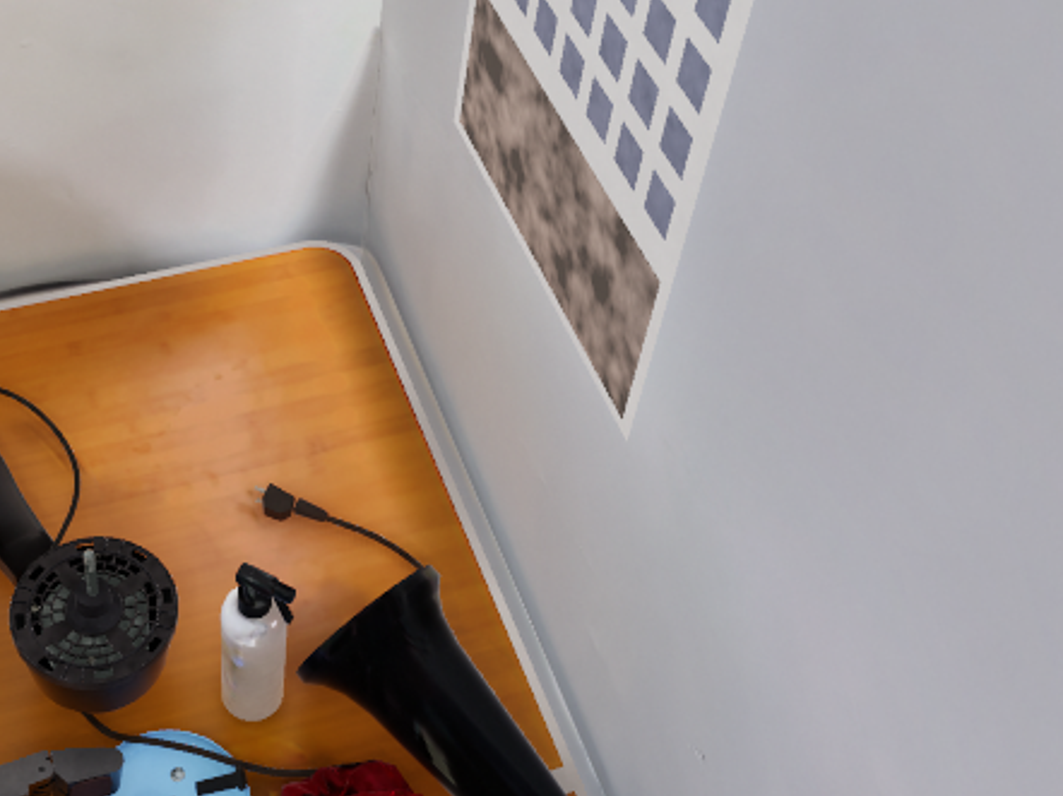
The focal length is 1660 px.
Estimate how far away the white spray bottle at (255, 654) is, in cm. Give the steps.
Real span ~ 4.9 cm
Endpoints: (221, 654), (286, 654)
Span in the image = 286 - 221 = 65 px
Distance from the camera = focal length * real span / span in the image = 1660 * 4.9 / 65 = 125.1 cm
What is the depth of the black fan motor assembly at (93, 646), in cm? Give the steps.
Real span ~ 13.4 cm
Endpoints: (93, 536), (93, 713)
Span in the image = 713 - 536 = 177 px
Distance from the camera = focal length * real span / span in the image = 1660 * 13.4 / 177 = 125.7 cm
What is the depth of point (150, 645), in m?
1.306
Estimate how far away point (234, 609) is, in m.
1.224
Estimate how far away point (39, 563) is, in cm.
129.5
